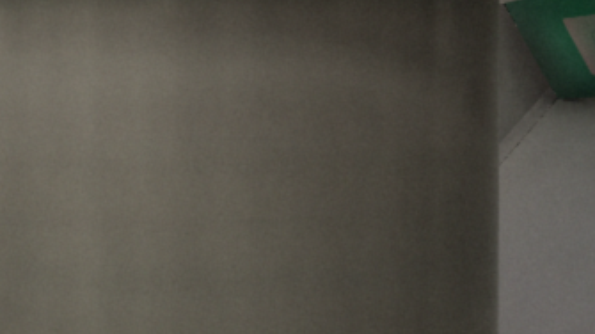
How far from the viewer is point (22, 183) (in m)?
0.07

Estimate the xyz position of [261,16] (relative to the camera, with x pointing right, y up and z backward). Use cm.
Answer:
(-0.2, 0.9, -6.4)

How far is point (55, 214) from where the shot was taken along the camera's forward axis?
68mm

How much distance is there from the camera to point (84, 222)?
6.7cm

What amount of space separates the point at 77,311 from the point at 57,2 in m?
0.02

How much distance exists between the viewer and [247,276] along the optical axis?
0.07 m

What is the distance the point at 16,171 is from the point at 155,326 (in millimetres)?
15

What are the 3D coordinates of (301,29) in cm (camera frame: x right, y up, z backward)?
(0.0, 0.9, -6.4)

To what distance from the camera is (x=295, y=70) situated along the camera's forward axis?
65mm

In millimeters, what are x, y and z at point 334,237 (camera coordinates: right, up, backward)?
(2, -4, -66)

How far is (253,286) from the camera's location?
0.07 metres

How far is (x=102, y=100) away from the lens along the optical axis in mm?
66

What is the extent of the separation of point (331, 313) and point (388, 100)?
1.4 centimetres

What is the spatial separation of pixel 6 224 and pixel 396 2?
3.1cm

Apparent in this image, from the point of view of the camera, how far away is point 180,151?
0.07 metres

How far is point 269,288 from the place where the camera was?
0.07m

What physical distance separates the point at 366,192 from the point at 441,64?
1.0cm
